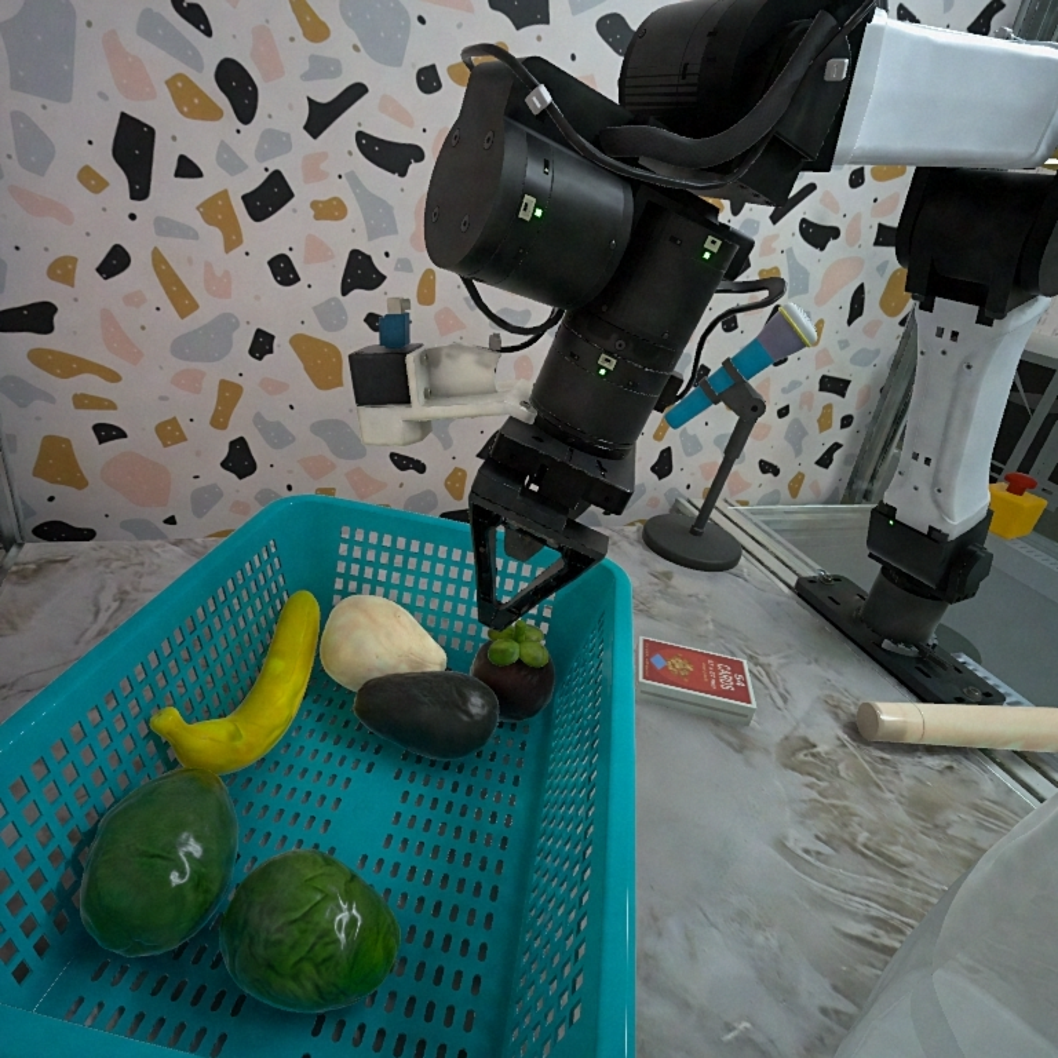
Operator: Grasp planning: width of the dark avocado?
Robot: Probably around 5.2 cm.
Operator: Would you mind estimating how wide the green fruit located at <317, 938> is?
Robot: Around 7.1 cm, I'd say.
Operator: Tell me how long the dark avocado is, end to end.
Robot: 9.0 cm end to end.
